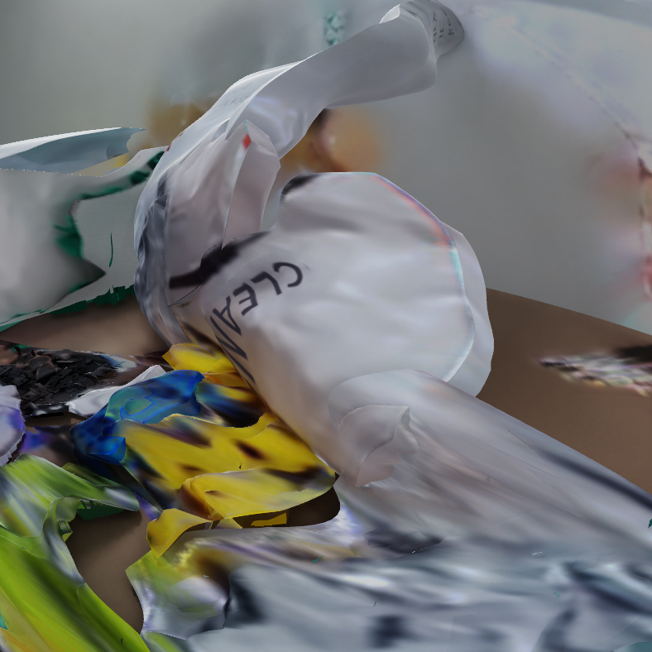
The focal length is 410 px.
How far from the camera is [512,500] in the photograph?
0.208 meters

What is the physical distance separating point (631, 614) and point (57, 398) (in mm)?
469

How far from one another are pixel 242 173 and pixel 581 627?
14.90 inches

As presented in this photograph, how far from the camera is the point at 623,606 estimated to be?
0.499ft

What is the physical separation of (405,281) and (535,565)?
19.9 cm

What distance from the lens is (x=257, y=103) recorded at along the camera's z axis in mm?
321

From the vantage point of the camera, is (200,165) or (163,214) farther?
(163,214)

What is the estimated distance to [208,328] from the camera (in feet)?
1.162

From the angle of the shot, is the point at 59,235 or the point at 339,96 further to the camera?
the point at 59,235

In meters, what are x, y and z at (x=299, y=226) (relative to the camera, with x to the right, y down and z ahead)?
(-0.019, -0.077, 0.308)

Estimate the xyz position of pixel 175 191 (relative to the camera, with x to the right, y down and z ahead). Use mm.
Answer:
(-151, -140, 385)

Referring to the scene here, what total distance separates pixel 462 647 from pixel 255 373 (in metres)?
0.227

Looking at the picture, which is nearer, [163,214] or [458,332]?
[458,332]

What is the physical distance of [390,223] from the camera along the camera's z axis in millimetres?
294

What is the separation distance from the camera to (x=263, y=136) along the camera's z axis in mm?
319

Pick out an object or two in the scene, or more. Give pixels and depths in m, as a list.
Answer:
- white sack (374, 263): 0.281 m

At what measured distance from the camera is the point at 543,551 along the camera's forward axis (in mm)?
198

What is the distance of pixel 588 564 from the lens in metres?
0.184
